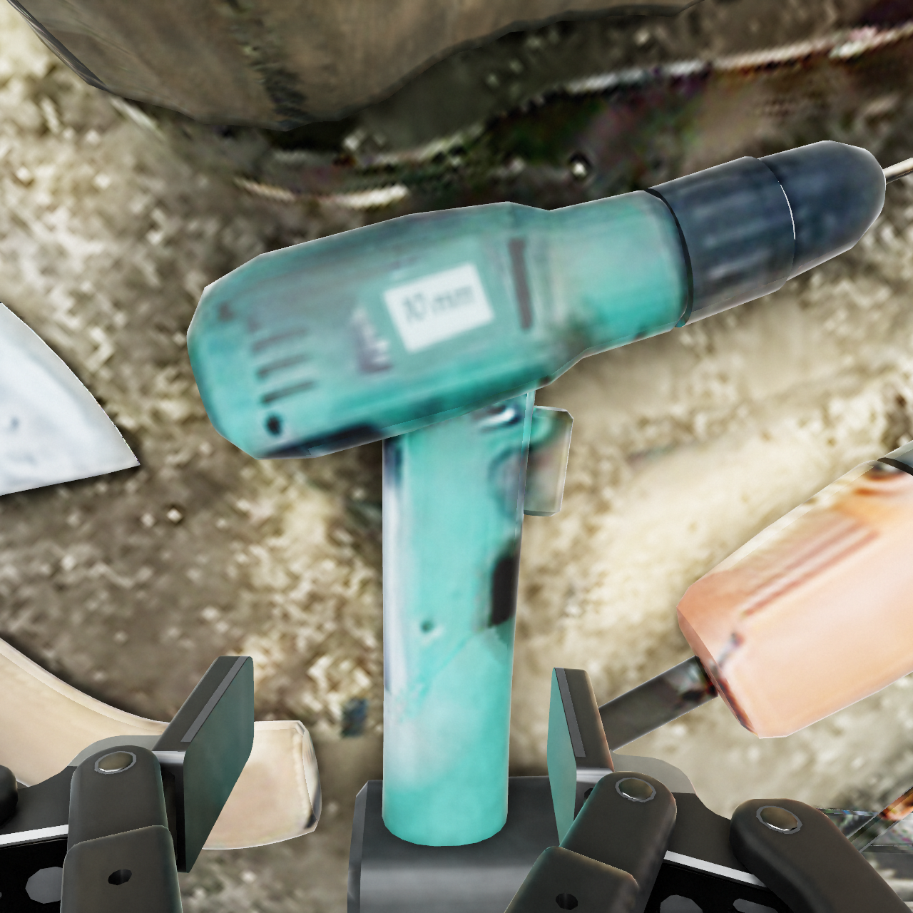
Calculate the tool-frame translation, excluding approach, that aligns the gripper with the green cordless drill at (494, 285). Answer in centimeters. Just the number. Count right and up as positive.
2.0, 8.7
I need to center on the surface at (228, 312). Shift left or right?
left
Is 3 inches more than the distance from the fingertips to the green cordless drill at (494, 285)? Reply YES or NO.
NO
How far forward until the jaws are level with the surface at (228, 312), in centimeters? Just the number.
4.1
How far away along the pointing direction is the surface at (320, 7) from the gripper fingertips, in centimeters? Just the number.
1.2
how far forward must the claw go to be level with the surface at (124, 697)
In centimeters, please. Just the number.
8.6
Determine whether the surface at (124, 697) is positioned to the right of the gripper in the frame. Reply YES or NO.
NO
